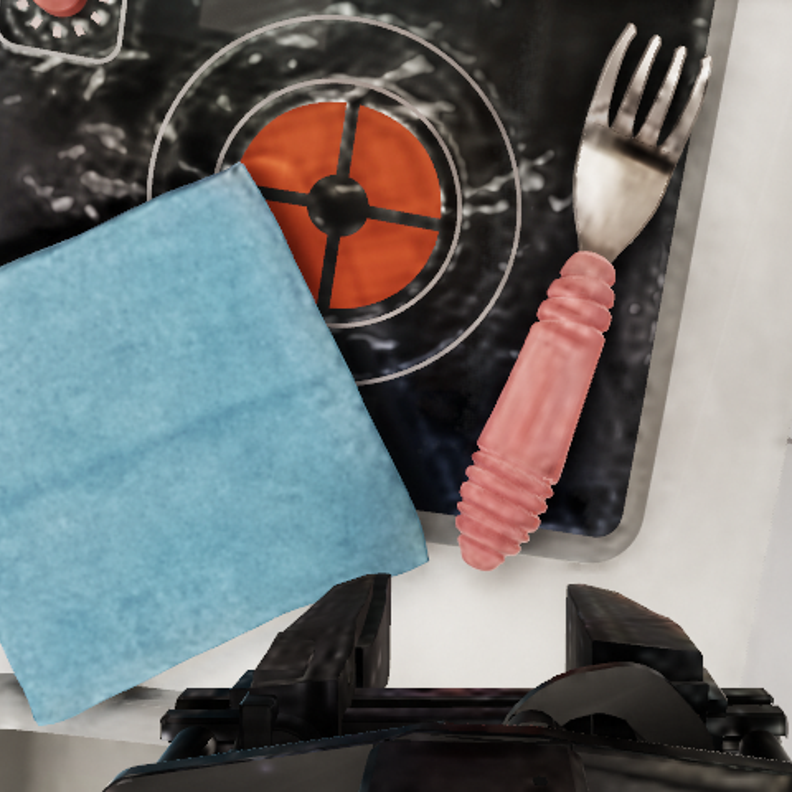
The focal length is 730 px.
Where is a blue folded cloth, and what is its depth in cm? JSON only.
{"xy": [94, 548], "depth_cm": 17.7}
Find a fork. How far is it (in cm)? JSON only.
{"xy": [525, 411], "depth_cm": 17.2}
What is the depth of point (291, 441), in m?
0.179
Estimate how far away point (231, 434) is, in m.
0.177
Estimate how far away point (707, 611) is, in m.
0.202
